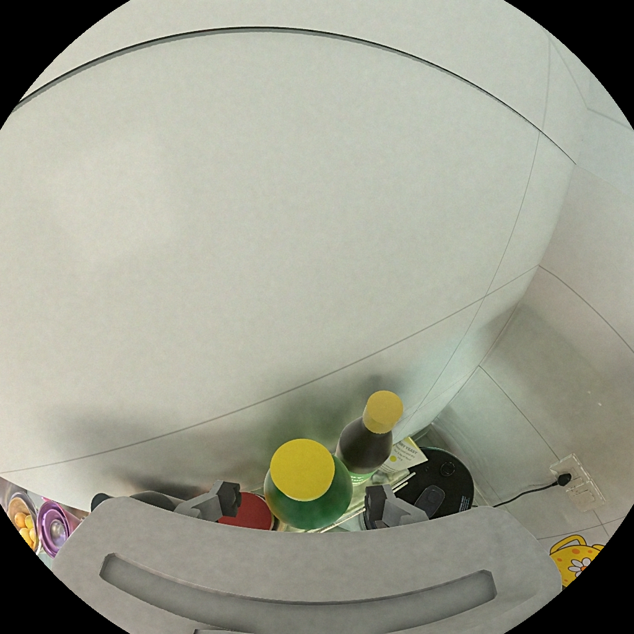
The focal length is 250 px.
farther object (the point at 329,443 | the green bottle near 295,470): The point at 329,443
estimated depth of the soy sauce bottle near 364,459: 8 in
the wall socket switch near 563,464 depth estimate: 12 in
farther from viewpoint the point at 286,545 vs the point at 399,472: The point at 399,472
